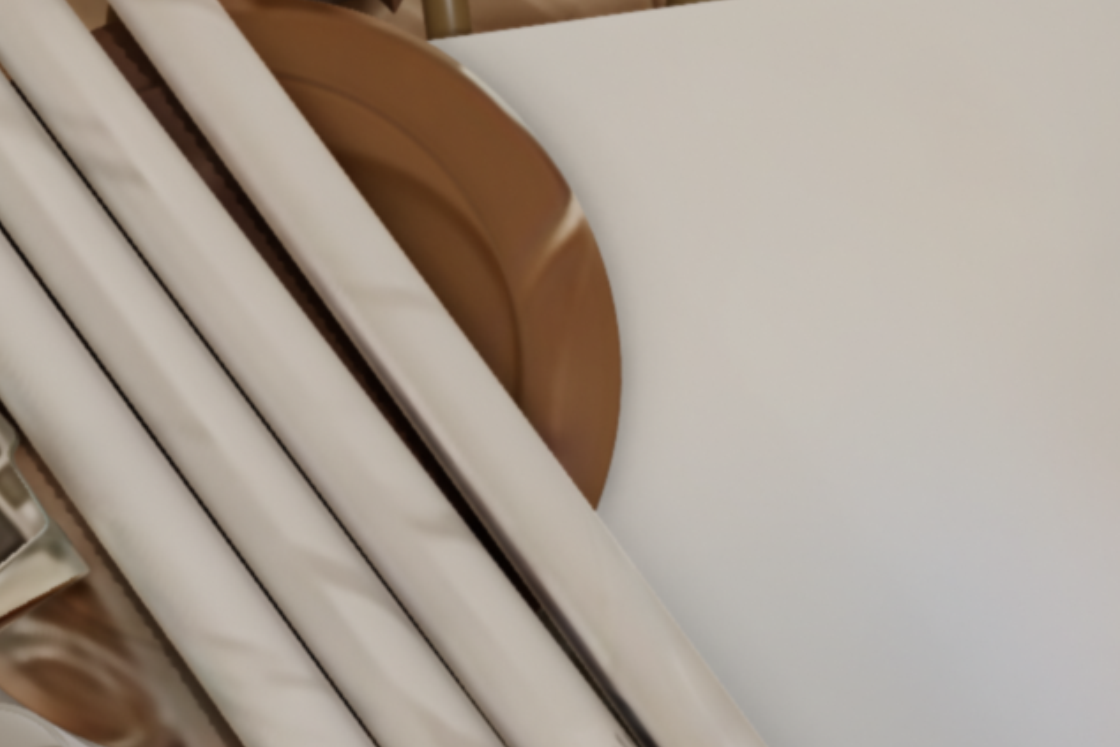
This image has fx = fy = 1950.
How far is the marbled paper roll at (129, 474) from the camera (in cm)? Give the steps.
Real size ~ 3.9 cm
Edges: (79, 511), (161, 452)
Size in the image = sqrt((161 - 79)**2 + (511 - 452)**2) = 101 px
Distance = focal length * real size / size in the image = 1950 * 3.9 / 101 = 75.3 cm
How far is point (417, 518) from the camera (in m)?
0.73
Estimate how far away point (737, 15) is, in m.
0.84
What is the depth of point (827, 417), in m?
0.79
